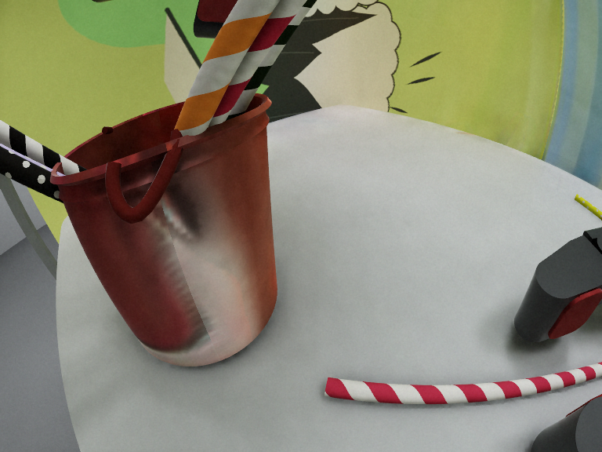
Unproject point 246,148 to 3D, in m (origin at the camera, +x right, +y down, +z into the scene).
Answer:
(-0.018, -0.026, 0.083)

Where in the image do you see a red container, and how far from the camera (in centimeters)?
[163,224], 7.1 centimeters

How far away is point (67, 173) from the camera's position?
0.081 metres

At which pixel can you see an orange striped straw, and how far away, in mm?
(222, 59), 52 mm

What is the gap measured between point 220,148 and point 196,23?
0.577 ft

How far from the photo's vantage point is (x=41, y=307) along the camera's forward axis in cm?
97.0

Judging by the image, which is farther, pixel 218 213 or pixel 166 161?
pixel 218 213

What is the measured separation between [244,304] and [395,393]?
0.076 meters

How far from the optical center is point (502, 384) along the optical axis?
80 mm

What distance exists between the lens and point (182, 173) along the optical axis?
0.067 metres

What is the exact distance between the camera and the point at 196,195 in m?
0.073

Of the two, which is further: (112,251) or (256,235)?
(256,235)

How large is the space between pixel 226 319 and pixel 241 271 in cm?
2.3

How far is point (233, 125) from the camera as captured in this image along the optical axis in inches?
2.82

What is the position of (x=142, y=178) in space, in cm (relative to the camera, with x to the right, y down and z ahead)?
(-4.3, -1.3, 6.2)

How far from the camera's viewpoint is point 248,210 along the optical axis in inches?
3.68

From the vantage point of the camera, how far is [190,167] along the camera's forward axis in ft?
0.222

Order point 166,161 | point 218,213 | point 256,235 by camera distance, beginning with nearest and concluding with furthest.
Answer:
point 166,161 → point 218,213 → point 256,235

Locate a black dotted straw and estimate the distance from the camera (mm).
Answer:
(24, 169), 54 mm

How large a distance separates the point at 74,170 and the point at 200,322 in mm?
88
